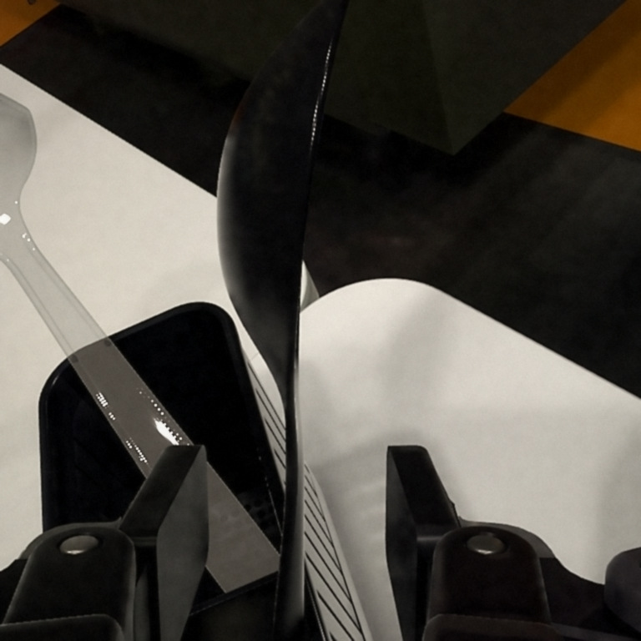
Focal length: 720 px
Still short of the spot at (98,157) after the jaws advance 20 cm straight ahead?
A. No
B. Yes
B

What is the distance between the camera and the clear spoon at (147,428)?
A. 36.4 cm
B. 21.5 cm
B

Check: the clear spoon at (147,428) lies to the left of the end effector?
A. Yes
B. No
A

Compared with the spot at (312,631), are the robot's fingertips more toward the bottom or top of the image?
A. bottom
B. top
B

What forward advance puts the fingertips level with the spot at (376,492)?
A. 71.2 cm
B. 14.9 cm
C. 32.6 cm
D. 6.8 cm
B

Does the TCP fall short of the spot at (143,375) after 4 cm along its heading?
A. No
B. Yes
B

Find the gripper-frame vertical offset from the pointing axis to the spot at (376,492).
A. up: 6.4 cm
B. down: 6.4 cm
B

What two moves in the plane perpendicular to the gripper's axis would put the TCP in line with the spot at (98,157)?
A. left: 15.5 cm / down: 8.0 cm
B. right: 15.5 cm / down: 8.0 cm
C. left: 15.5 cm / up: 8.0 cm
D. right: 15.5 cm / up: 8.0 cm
C

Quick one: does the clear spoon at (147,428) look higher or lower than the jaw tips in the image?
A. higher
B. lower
A

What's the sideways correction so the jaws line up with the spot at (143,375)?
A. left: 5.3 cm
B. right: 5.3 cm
A

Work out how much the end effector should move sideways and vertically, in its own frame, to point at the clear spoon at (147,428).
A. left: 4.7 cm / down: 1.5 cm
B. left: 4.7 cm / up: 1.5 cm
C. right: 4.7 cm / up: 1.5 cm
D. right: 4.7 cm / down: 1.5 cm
A

